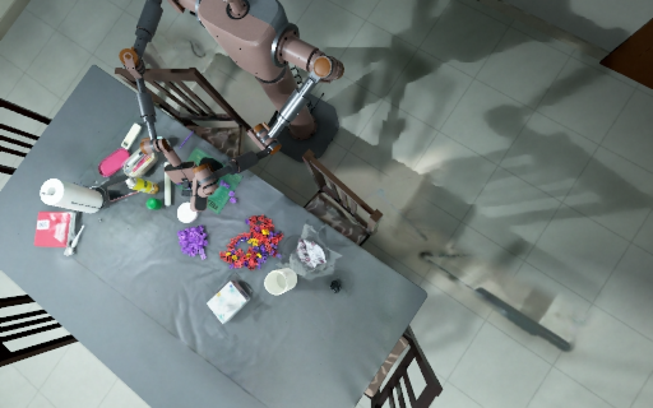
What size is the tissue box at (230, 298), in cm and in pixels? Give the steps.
Actual size: about 15.9 cm
Edge pixels: (215, 314), (241, 288)
Size in the image = sqrt((241 - 215)^2 + (314 - 288)^2) = 37 px
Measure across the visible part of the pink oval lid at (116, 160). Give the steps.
Actual size: about 18.9 cm
Edge pixels: (100, 173), (128, 151)
Size in the image = sqrt((128 - 100)^2 + (173 - 151)^2) = 36 px
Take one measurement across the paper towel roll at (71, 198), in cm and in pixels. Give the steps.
Actual size: about 11.4 cm
Edge pixels: (69, 208), (74, 185)
Size in the image = sqrt((74 - 69)^2 + (208 - 185)^2) = 24 px
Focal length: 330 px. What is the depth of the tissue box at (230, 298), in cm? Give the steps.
Depth = focal length * actual size / size in the image = 330 * 15.9 / 37 = 141.8 cm
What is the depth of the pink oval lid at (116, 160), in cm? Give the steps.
Depth = focal length * actual size / size in the image = 330 * 18.9 / 36 = 173.2 cm
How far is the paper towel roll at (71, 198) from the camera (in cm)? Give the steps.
Depth = focal length * actual size / size in the image = 330 * 11.4 / 24 = 156.8 cm
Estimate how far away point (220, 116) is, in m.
1.923
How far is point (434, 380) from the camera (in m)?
1.186
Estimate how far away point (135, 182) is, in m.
1.512
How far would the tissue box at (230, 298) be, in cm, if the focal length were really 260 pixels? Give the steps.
Depth = focal length * actual size / size in the image = 260 * 15.9 / 37 = 111.7 cm
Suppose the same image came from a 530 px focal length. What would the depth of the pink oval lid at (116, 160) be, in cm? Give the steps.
Depth = focal length * actual size / size in the image = 530 * 18.9 / 36 = 278.2 cm
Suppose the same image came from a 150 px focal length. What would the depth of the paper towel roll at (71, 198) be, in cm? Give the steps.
Depth = focal length * actual size / size in the image = 150 * 11.4 / 24 = 71.2 cm
